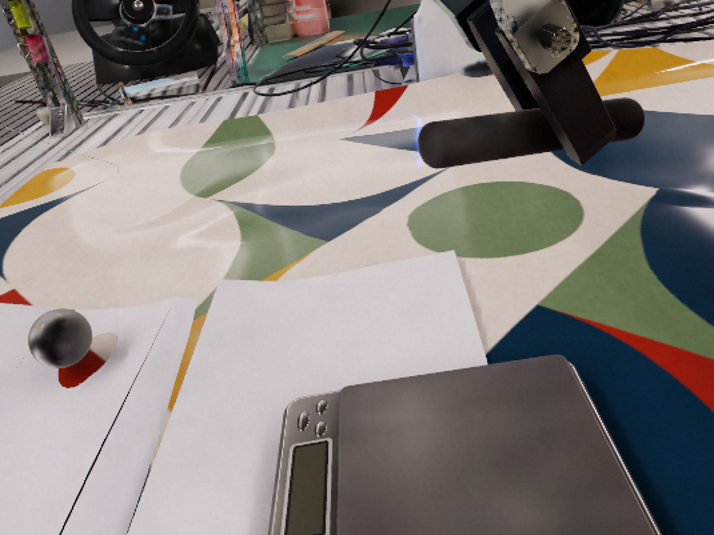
Question: I need the actual distance from the shiny grey ball at pixel (x=59, y=344) to the steering wheel at pixel (x=163, y=39), not the on-screen one. Report lengths in centimetres.
Answer: 119.2 cm

Question: I need the actual distance from point (x=154, y=227) to point (x=287, y=358), not the on-screen one. Report lengths in centimetres.
Answer: 24.3 cm

Question: I need the actual distance from point (x=182, y=376) to the dark bar at pixel (x=487, y=128), not the on-screen one. Report lengths in centimetres.
Answer: 20.9 cm

Question: I need the actual distance from point (x=653, y=35) to point (x=395, y=194), not the on-screen one. Report lengths in centimetres.
Answer: 55.2 cm

Question: I need the actual distance from point (x=489, y=139) to point (x=473, y=31), not the on-screen one. Report lengths in centimetres.
Answer: 3.8 cm

